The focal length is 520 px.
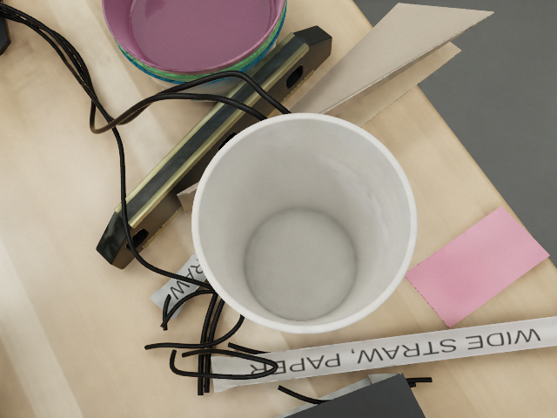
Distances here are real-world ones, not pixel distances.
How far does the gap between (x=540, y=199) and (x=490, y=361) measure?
1213 millimetres

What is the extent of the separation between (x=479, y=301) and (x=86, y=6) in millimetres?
359

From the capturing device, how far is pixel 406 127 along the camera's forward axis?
1.203 feet

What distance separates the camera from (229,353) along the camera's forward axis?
0.284m

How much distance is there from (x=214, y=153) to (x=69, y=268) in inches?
4.92

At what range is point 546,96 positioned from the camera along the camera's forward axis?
146.3 cm

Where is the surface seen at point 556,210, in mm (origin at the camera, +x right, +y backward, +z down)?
(739, -1380, 3)

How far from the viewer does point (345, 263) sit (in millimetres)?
340

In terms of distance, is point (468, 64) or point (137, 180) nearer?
point (137, 180)

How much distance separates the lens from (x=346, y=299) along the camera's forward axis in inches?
12.80

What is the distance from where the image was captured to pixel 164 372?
12.92 inches

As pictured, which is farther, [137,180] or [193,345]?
[137,180]

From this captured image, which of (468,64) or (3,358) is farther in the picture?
(468,64)

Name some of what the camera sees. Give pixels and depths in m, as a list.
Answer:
- pink sticky note [468, 273]: 0.336 m
- thin cable [124, 192]: 0.315 m
- wrapped straw [322, 355]: 0.310 m
- large white cup [325, 207]: 0.338 m
- black cable [255, 111]: 0.266 m

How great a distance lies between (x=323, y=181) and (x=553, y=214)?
4.215 feet

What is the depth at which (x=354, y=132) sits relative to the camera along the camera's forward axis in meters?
0.240

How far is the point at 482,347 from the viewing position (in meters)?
0.308

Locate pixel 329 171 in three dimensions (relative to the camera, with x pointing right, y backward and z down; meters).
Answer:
(0.028, -0.289, -0.021)
